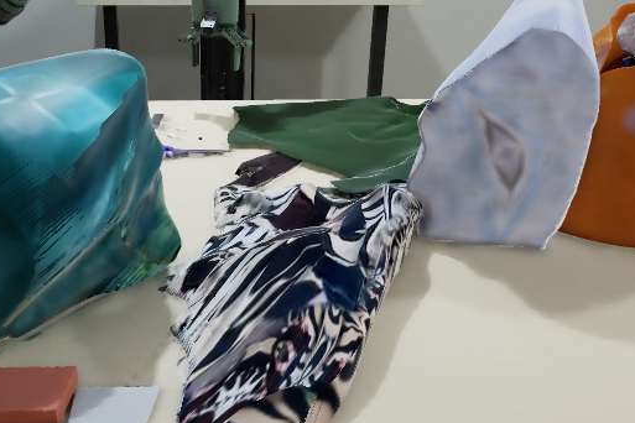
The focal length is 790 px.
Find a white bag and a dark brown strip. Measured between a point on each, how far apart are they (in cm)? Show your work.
White bag: at (469, 193), depth ≈ 115.3 cm
Dark brown strip: at (272, 161), depth ≈ 144.9 cm
Offset in the image plane ≈ 28.4 cm
Depth offset = 144.9 - 115.3 = 29.6 cm
Total distance = √(offset in the image plane² + depth offset²) = √(28.4² + 29.6²) = 41.0 cm
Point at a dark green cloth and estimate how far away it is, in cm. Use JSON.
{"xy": [371, 135], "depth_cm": 156.6}
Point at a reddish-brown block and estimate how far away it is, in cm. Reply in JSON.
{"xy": [42, 397], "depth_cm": 82.3}
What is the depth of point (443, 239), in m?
1.188
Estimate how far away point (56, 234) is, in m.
0.874
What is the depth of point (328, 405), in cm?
82.5
